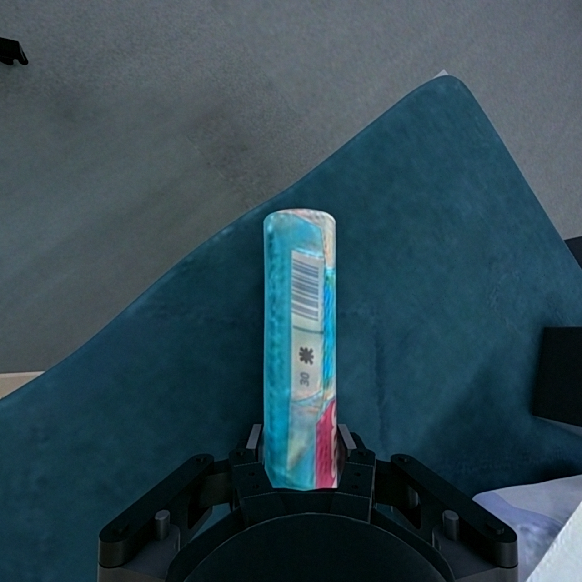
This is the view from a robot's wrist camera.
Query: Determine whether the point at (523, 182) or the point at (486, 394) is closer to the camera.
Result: The point at (486, 394)
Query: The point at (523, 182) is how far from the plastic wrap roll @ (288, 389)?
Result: Around 38.8 cm
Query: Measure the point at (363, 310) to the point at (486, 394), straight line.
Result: Around 16.4 cm
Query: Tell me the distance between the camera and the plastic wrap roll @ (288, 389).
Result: Around 16.9 cm
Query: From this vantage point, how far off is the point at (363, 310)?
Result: Around 25.8 cm
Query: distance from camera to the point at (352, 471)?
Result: Around 12.6 cm
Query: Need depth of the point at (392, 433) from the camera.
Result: Around 25.5 cm
